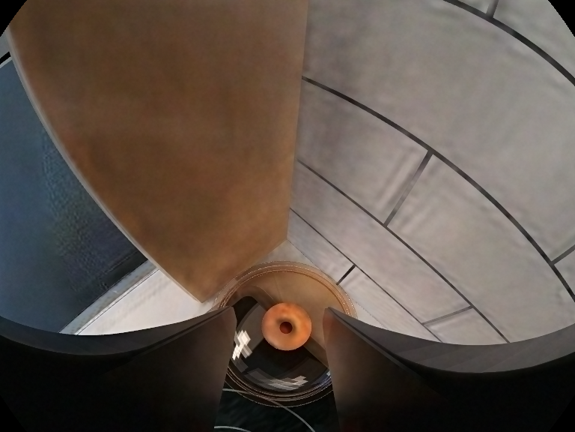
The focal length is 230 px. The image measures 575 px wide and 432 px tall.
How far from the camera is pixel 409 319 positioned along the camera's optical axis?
10.2 centimetres

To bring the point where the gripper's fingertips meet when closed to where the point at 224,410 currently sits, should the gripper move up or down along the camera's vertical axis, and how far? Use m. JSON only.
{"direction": "down", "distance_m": 0.063}

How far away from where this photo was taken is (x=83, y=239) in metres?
0.212

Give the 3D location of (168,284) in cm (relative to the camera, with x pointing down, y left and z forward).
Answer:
(4.5, 7.8, 13.6)

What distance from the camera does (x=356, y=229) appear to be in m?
0.097

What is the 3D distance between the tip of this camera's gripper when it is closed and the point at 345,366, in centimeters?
4.3

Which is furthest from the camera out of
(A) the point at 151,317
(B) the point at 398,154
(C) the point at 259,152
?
(A) the point at 151,317

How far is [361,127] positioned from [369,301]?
0.100 m

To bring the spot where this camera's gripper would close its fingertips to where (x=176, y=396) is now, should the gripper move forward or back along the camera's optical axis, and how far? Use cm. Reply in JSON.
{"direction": "back", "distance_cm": 5.7}

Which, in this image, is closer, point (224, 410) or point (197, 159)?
point (197, 159)

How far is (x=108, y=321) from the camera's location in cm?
11.5

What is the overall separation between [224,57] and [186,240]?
65mm

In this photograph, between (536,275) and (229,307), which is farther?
(229,307)

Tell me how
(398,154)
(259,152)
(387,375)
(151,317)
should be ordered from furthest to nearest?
(151,317), (259,152), (398,154), (387,375)

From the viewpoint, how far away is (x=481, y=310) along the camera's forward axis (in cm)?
6.1

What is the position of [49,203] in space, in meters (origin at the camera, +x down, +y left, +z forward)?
(-0.013, 0.255, 0.156)

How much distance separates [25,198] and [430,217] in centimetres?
32.0

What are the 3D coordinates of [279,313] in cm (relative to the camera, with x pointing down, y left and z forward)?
(4.8, 0.4, 10.7)

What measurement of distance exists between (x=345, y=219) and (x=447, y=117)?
6.2 cm

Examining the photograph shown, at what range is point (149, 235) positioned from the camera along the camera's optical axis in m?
0.068

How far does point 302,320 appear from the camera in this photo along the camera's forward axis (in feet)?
0.343

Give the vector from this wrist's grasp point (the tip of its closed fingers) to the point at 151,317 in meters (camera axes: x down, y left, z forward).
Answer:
(0.022, 0.083, 0.028)

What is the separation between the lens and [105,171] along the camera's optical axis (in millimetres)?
44

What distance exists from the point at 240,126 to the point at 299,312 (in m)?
0.086

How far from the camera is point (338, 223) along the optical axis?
0.344 feet

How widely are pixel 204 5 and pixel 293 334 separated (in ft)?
0.411
